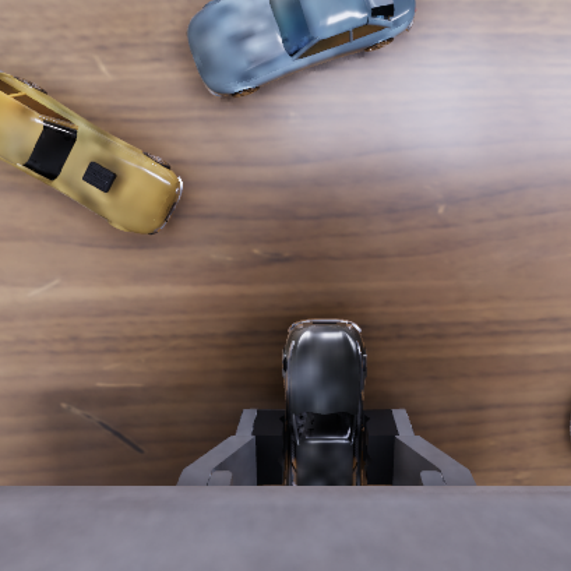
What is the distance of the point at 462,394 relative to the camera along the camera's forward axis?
0.174 m

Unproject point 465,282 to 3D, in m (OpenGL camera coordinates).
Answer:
(0.069, 0.001, -0.161)

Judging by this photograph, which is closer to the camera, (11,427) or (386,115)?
(386,115)

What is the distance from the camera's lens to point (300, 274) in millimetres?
164

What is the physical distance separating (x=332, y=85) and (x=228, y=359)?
11.0 cm

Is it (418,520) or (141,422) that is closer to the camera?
(418,520)

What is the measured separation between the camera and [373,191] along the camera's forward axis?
0.504 feet

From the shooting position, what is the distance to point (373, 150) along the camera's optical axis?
14.9 centimetres

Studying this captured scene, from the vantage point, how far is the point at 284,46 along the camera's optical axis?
5.10 inches

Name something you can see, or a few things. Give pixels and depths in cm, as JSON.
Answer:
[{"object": "yellow toy car", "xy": [106, 162], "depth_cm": 14.5}, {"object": "dark silver toy car", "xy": [337, 422], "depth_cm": 14.6}]

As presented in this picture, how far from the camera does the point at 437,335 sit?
0.549 ft

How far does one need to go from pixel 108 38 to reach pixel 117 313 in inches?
3.87

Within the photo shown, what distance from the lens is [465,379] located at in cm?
17.2

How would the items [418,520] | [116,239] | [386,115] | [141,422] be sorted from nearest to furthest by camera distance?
[418,520] → [386,115] → [116,239] → [141,422]

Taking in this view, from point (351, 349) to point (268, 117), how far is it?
84mm

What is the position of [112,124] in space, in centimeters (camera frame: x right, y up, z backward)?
(-6.0, 5.7, -15.4)

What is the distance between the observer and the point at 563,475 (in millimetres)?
181

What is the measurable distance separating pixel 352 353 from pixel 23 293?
0.416 ft
